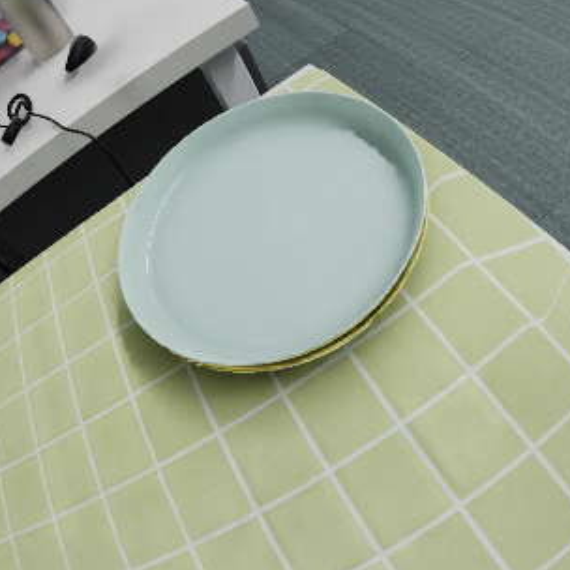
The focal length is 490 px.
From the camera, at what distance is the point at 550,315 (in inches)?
8.50

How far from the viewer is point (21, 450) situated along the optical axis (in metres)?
0.279

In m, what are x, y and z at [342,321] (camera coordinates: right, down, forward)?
(0.028, 0.018, 0.240)

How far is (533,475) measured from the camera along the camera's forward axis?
7.38 inches

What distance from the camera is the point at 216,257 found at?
0.285 metres

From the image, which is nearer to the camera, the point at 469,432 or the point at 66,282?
the point at 469,432

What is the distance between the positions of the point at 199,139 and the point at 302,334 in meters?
0.161

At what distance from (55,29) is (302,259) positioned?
0.532 metres

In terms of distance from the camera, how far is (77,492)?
254 mm

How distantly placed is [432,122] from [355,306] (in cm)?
117.0

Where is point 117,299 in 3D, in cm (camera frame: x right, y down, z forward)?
(-11.0, 1.2, 31.4)

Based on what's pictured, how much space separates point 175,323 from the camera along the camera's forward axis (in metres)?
0.272

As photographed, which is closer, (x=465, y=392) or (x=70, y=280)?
(x=465, y=392)

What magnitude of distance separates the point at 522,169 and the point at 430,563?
3.661ft

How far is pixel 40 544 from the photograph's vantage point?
24.3 cm

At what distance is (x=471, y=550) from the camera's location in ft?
0.598
